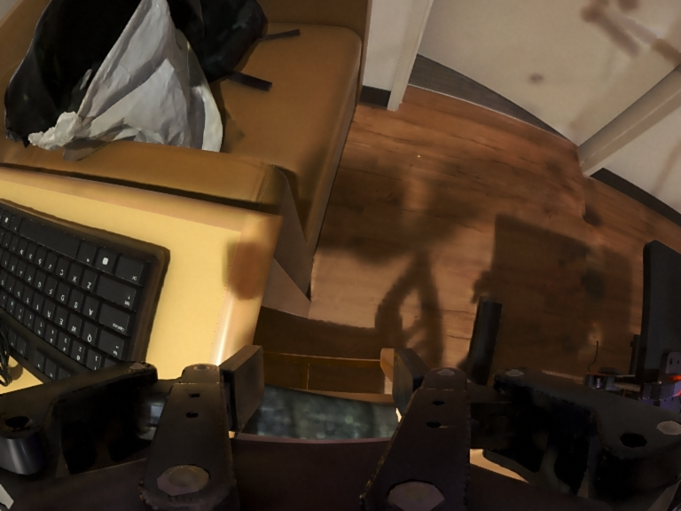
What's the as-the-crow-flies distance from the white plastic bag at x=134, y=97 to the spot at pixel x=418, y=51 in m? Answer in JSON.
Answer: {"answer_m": 1.27}
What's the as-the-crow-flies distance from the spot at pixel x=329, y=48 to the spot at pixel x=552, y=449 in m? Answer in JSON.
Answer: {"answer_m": 0.79}
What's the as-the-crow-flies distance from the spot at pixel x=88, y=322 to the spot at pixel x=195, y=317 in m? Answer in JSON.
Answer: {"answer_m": 0.09}
